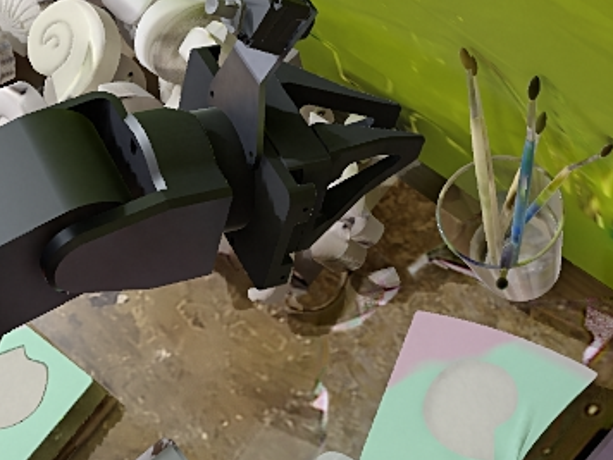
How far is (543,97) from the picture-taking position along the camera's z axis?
65.9cm

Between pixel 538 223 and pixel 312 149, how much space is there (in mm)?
279

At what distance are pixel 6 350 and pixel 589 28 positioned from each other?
1.459 feet

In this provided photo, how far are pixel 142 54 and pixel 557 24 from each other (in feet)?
1.161

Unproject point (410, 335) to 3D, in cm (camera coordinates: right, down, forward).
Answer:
(6.2, 6.3, 75.8)

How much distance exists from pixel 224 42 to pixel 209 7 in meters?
0.305

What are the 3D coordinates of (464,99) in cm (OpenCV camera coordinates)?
(9.4, -7.8, 75.6)

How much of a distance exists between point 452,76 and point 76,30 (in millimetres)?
269

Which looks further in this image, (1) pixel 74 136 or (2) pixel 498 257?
(2) pixel 498 257

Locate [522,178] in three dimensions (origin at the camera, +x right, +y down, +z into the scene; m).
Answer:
(0.116, -0.028, 0.686)

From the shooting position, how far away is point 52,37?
0.862 meters

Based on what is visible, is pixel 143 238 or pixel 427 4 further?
pixel 427 4

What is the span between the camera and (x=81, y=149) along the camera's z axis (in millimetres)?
520

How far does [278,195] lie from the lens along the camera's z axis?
53.3 centimetres

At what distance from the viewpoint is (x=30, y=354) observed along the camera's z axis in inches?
31.36

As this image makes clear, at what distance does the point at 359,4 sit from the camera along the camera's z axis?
0.738 m

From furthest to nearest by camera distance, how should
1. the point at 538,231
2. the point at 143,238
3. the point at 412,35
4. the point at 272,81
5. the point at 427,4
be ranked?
the point at 538,231, the point at 412,35, the point at 427,4, the point at 272,81, the point at 143,238

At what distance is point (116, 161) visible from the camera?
0.552m

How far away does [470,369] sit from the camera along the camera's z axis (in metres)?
0.745

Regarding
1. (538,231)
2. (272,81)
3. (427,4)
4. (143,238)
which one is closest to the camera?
(143,238)

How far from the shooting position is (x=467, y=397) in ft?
2.421

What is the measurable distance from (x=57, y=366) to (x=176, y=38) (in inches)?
8.88

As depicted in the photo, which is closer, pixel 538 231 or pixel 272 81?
pixel 272 81
